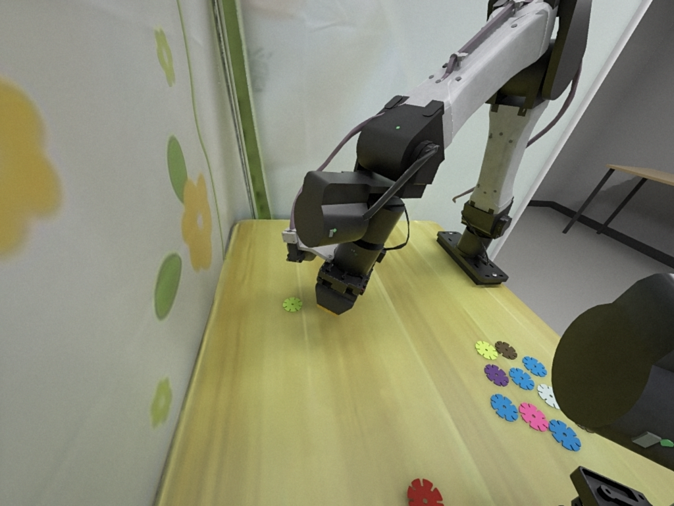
**Question:** Of the red snowflake block at (421, 493) and the pink snowflake block at (529, 418), is the latter farther from the camera?
**Answer:** Yes

**Question:** Could you check which is nearer to the camera, the blue snowflake block at (525, 382) or point (513, 346)?
**Answer:** The blue snowflake block at (525, 382)

**Question:** Depth to point (523, 67), please.
**Answer:** Approx. 276 mm

**Question:** Which sits in front relative to the camera, point (567, 2) or the purple snowflake block at (492, 376)?
**Answer:** Point (567, 2)

**Question:** depth from camera for point (450, 451)
**Answer:** Approx. 273 mm

**Question:** Work out how far point (485, 67) is from the camera's viewpoint.
**Answer:** Approx. 242 mm

**Question:** How far off is point (351, 452) from whoever took this picture?
**Answer:** Approx. 261 mm

